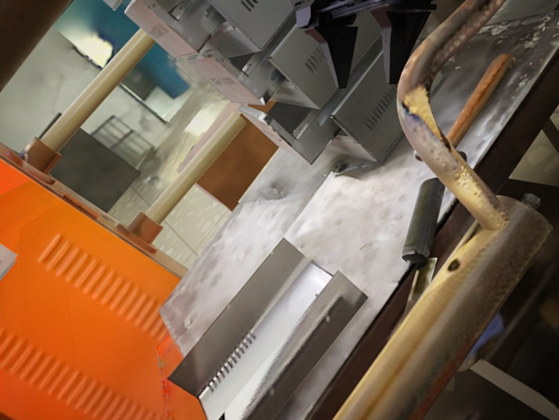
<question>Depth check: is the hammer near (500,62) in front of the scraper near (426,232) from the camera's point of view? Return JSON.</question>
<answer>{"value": false}</answer>
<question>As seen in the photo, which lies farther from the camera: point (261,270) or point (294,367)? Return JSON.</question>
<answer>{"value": "point (261,270)"}</answer>
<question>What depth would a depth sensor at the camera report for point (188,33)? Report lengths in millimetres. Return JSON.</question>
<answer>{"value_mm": 693}</answer>
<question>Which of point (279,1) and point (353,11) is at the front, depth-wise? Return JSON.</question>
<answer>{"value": "point (353,11)"}</answer>
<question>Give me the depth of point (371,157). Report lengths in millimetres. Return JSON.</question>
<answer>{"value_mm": 769}</answer>
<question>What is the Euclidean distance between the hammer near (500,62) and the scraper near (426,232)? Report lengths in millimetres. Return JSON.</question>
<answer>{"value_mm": 268}</answer>
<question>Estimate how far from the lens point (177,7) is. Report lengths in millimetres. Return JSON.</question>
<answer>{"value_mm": 681}</answer>
